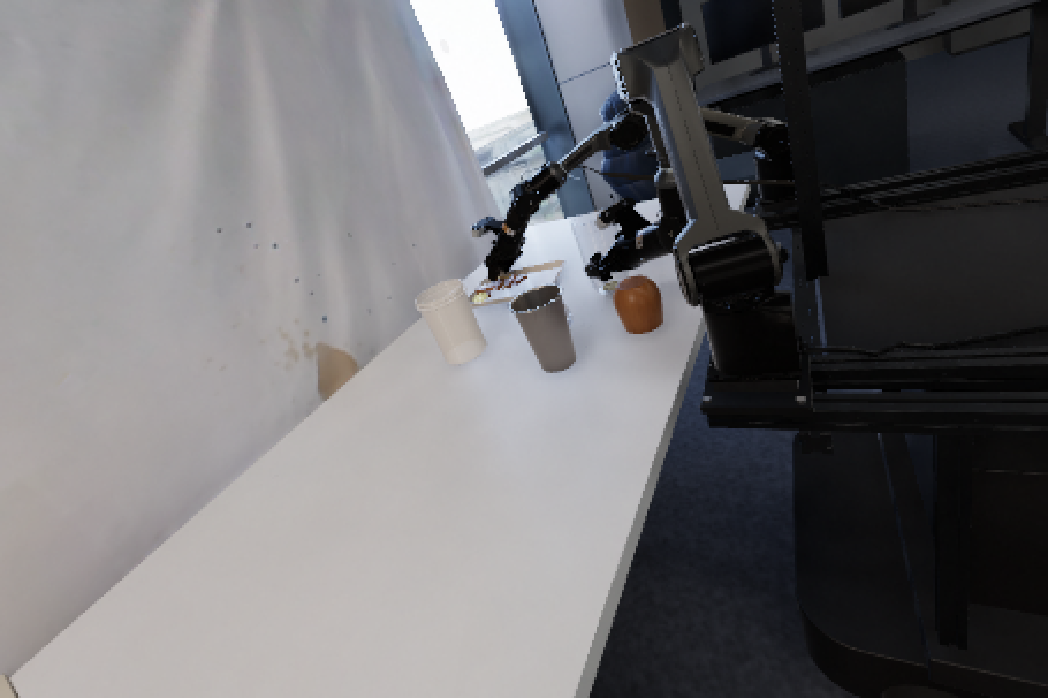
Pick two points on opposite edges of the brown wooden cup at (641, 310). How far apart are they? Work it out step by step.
Actual span ≈ 9.4 cm
Edges: (630, 276), (648, 331)
Span in pixels = sqrt((648 - 630)^2 + (331 - 276)^2) = 58 px
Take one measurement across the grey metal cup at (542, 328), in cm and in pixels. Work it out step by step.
Actual span ≈ 14.3 cm
Edges: (533, 288), (552, 373)
Span in pixels = sqrt((552 - 533)^2 + (373 - 288)^2) = 87 px
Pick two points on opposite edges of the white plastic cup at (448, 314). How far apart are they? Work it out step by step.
Actual span ≈ 16.4 cm
Edges: (437, 285), (465, 361)
Span in pixels = sqrt((465 - 437)^2 + (361 - 285)^2) = 81 px
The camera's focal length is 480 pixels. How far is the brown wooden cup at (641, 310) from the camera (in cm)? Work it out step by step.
Distance = focal length * actual span / span in pixels = 480 * 9.4 / 58 = 77.8 cm
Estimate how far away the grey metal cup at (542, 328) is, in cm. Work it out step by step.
Distance = focal length * actual span / span in pixels = 480 * 14.3 / 87 = 78.9 cm
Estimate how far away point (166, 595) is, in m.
0.647
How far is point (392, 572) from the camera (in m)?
0.539
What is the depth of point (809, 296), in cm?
75.0
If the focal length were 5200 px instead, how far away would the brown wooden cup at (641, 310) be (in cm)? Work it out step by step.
Distance = focal length * actual span / span in pixels = 5200 * 9.4 / 58 = 842.8 cm
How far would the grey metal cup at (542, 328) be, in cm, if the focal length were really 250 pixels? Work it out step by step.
Distance = focal length * actual span / span in pixels = 250 * 14.3 / 87 = 41.1 cm
